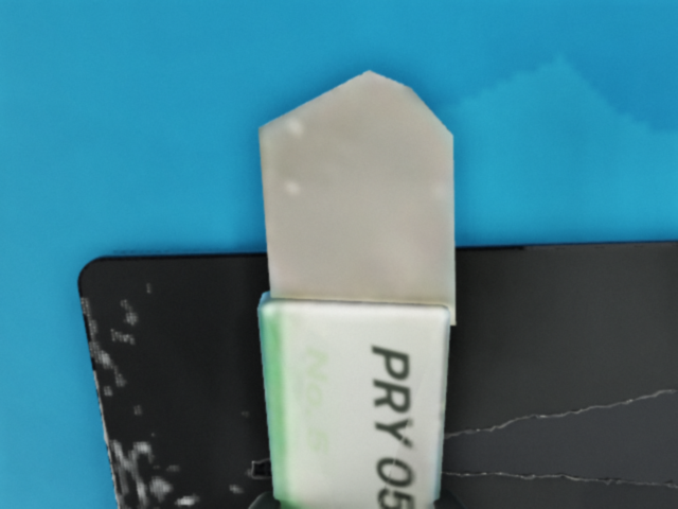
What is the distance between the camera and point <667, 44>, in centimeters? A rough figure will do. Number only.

10

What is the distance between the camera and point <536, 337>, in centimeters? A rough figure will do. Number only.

11

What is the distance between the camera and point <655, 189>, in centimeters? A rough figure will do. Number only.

11

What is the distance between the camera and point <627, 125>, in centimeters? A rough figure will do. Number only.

10

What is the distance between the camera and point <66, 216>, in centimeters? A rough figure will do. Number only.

11

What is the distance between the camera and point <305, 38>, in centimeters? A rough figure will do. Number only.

10

